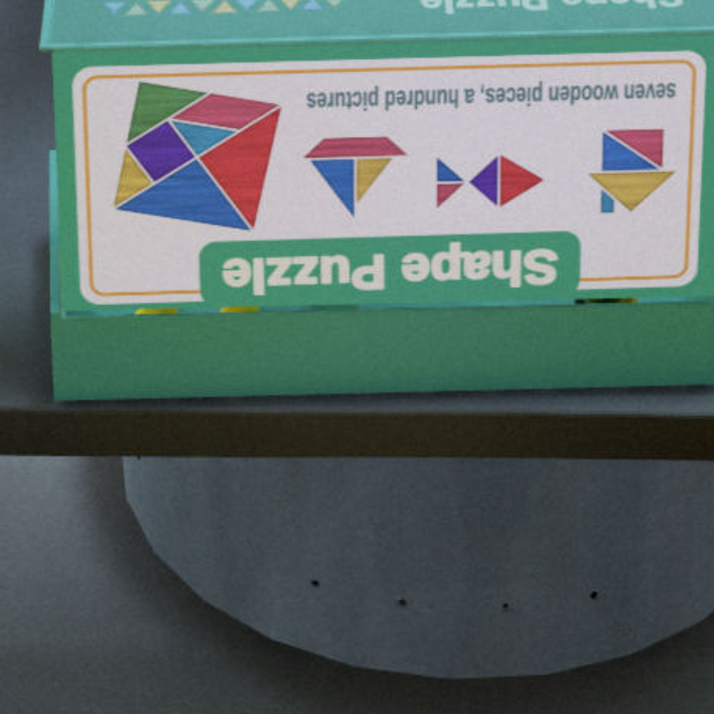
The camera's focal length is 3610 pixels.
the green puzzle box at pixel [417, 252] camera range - 1.64 m.
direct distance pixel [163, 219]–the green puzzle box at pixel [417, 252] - 0.12 m.
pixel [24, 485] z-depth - 2.77 m.
